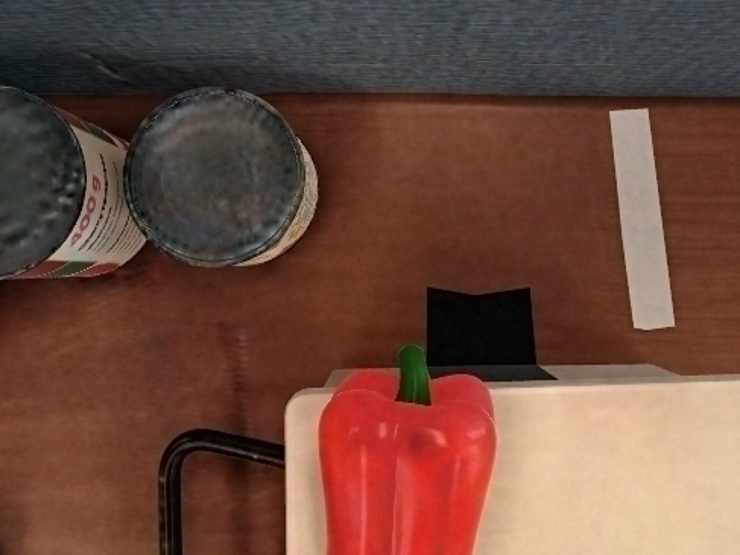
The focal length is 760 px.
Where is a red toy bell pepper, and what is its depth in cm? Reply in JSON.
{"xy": [391, 542], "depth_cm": 17.6}
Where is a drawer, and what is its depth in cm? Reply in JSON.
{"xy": [245, 452], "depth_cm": 27.5}
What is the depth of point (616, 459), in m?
0.217
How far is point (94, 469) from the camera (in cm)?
31.8
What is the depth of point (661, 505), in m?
0.216
